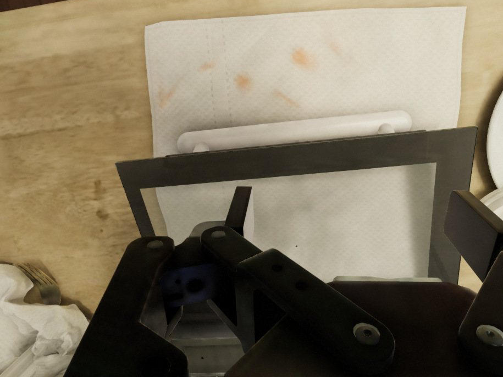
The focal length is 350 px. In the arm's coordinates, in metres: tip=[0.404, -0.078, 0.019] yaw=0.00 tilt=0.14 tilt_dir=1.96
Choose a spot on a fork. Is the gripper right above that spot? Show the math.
Fork: at (49, 292)
Spot straight below the gripper: (331, 155)
Error right in the picture ≈ -0.301 m
Error up in the picture ≈ -0.172 m
Picture right, in the arm's axes = (cos(yaw), sin(yaw)) = (cos(0.00), sin(0.00)) = (1.000, 0.000)
Picture up, in the arm's axes = (-sin(yaw), cos(yaw)) = (0.000, 1.000)
Move = error right × picture right + error up × picture up = -0.301 × (1.000, 0.000) + (-0.172) × (0.000, 1.000) = (-0.301, -0.172) m
New position = tip + move = (0.404, -0.078) + (-0.301, -0.172) = (0.103, -0.250) m
Distance to move = √((-0.301)² + (-0.172)²) = 0.347 m
Lined up (within 0.02 m)? 0.347 ≥ 0.02, so no
